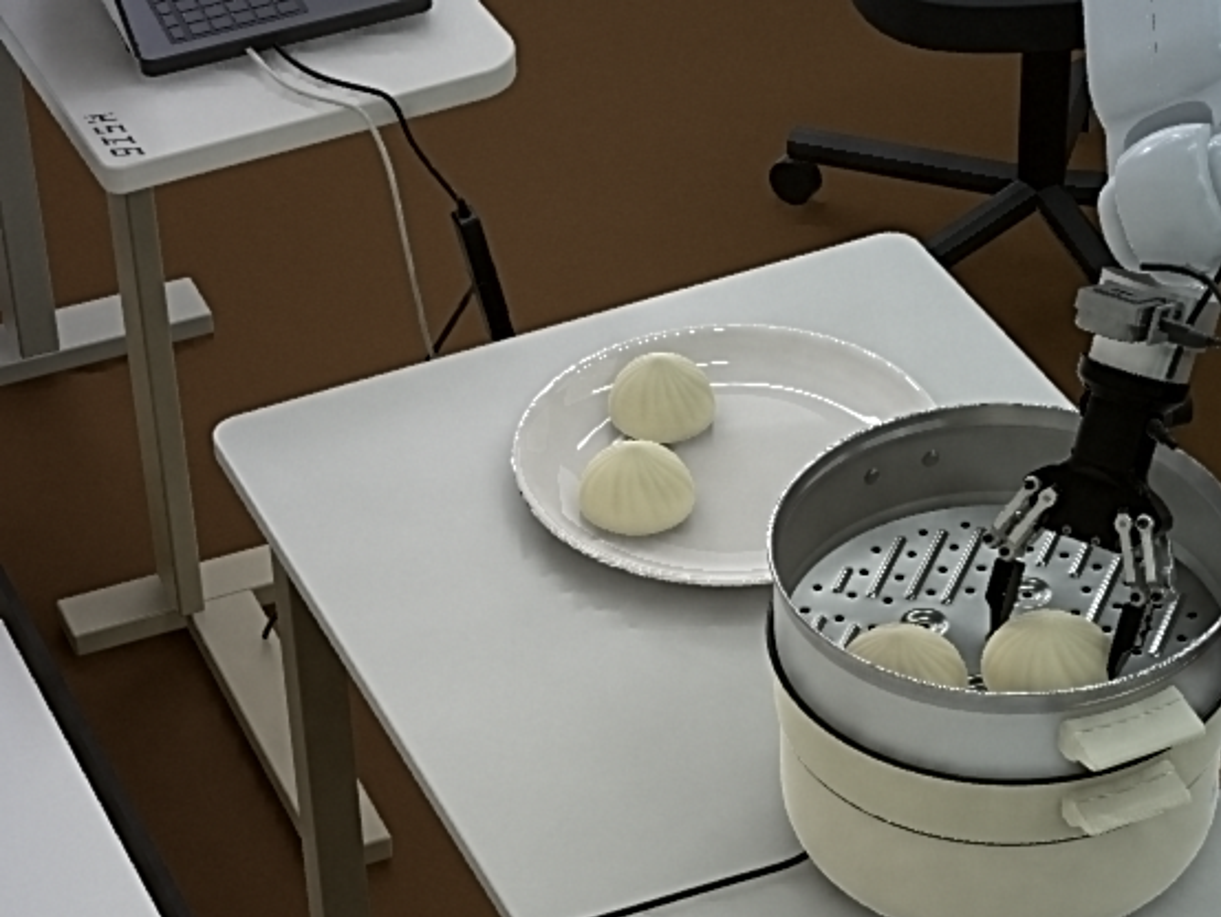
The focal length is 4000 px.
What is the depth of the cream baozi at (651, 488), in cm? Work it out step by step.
True span ≈ 8.1 cm
Edge pixels: (580, 488), (694, 488)
Span in pixels = 694 - 580 = 114 px
Distance from the camera = focal length × true span / span in pixels = 4000 × 8.1 / 114 = 284.2 cm
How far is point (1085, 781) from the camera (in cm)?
242.5
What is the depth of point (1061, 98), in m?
4.272
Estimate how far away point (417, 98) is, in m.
3.072
